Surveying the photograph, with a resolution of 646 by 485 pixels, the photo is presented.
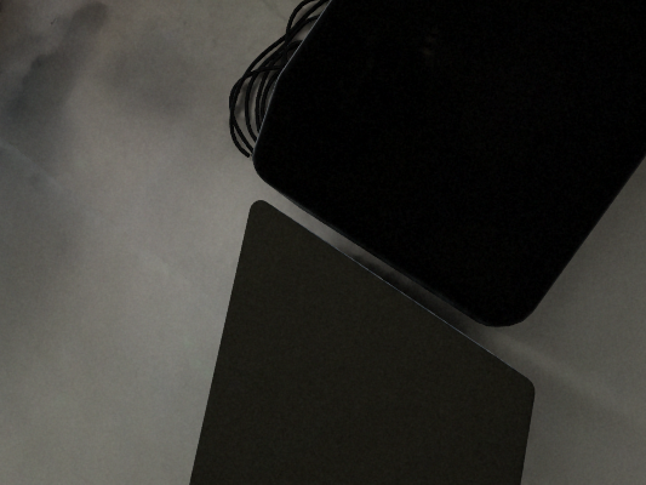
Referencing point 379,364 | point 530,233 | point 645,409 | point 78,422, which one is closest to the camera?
point 379,364

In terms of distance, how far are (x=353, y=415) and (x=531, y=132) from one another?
0.277 metres

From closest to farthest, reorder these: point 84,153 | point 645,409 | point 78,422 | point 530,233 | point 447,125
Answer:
point 530,233 < point 447,125 < point 645,409 < point 78,422 < point 84,153

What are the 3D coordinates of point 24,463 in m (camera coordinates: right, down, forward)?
(-0.467, 0.346, 0.675)

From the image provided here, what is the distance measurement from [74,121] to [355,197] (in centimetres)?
62.1

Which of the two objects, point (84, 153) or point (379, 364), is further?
point (84, 153)

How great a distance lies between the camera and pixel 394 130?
424mm

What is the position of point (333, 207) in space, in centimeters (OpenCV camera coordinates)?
(1.0, -3.3, 43.0)

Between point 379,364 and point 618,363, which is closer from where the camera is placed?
point 379,364

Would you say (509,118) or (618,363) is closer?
(509,118)

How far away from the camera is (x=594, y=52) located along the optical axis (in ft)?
1.262

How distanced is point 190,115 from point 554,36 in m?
0.516

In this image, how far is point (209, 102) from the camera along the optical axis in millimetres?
698

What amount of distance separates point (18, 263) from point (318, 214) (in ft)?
2.014

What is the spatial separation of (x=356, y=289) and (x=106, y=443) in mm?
517

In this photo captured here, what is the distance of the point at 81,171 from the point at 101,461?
467 mm

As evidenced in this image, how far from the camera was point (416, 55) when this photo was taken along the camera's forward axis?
0.431 meters

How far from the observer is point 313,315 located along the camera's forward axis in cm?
36.1

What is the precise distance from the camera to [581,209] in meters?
0.368

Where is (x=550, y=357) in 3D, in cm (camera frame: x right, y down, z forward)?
(24.8, 12.5, 49.8)

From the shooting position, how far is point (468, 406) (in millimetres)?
317

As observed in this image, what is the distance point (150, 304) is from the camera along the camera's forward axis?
2.167ft

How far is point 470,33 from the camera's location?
0.419 metres
